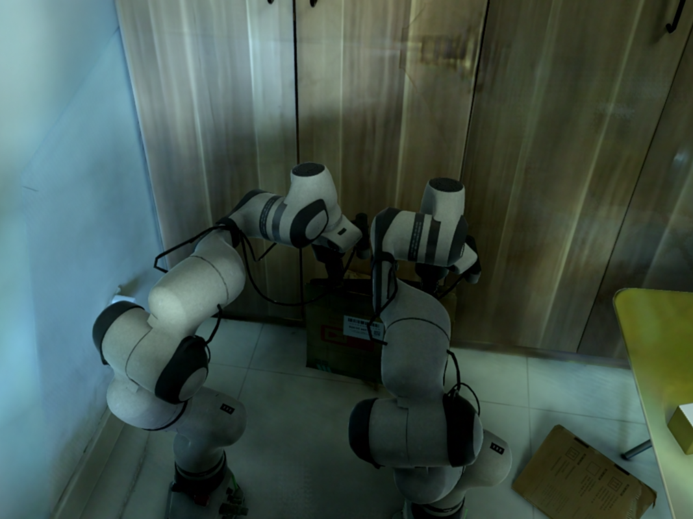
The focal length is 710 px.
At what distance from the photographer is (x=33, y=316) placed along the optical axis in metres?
1.424

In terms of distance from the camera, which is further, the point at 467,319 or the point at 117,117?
the point at 467,319

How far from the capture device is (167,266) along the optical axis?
209.1 centimetres

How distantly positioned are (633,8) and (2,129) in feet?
3.984

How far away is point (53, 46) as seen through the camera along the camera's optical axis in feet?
4.447

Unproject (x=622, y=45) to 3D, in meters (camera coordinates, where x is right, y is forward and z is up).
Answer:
(0.565, 1.462, 0.438)

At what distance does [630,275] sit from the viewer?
72.65 inches

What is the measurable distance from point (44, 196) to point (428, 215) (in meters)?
0.760

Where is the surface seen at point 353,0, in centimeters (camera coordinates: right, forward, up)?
(1.5, 147.8, 54.0)

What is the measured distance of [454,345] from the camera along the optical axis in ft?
6.993

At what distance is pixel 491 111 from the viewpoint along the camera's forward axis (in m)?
1.595

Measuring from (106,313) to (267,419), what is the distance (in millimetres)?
824

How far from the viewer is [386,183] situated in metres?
1.765

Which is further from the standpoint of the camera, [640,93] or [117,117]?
[117,117]

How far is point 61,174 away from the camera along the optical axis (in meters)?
1.452

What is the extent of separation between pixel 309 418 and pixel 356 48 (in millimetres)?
983

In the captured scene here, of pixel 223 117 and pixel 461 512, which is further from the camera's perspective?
pixel 223 117
